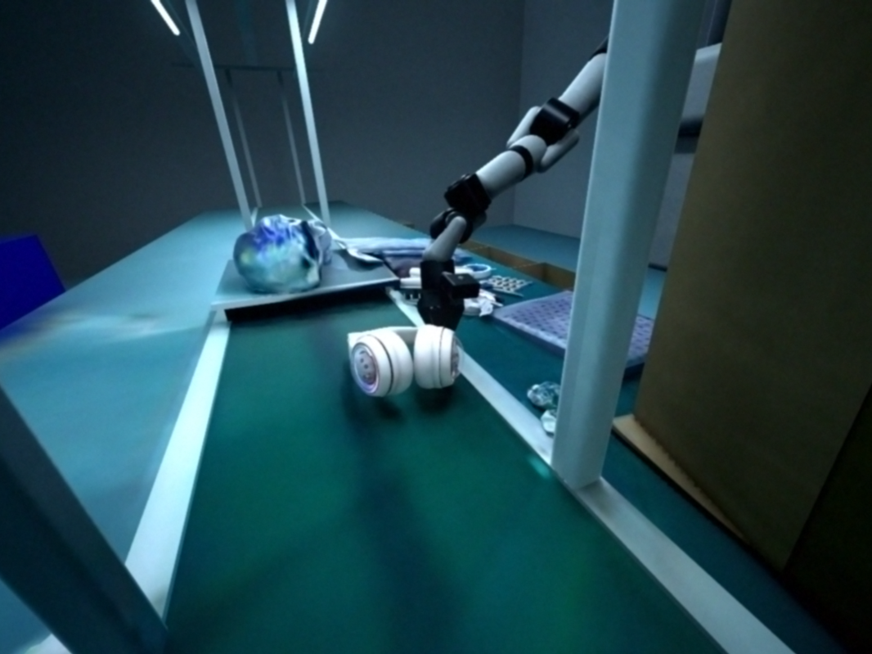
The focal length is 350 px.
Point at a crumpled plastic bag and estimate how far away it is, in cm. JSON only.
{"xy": [270, 257], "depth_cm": 76.0}
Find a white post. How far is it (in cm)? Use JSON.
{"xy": [617, 208], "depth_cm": 25.1}
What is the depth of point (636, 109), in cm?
22.4
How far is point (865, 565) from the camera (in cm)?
22.3
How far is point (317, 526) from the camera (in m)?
0.34
